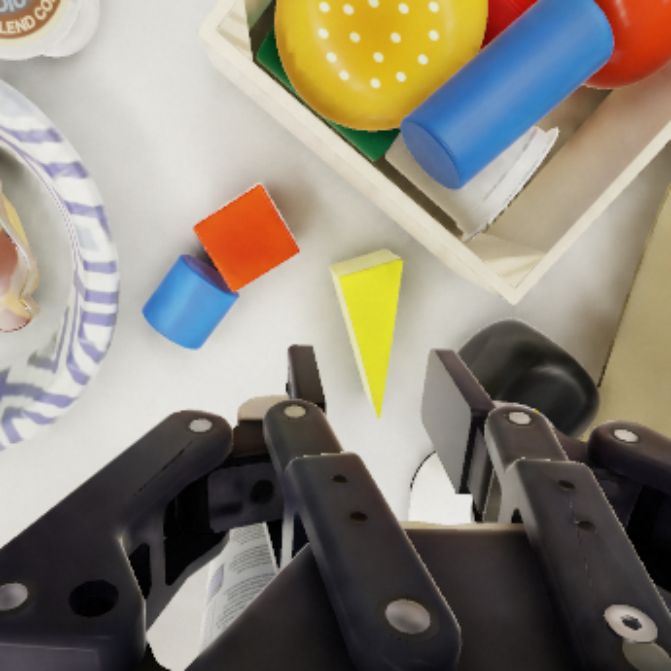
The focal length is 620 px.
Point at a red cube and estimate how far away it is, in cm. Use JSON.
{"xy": [263, 234], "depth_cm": 22.8}
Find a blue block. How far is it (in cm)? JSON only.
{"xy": [563, 47], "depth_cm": 18.0}
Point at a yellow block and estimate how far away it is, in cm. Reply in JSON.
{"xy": [356, 284], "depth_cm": 23.3}
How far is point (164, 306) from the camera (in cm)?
23.8
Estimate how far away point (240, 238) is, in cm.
22.8
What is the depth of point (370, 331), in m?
0.238
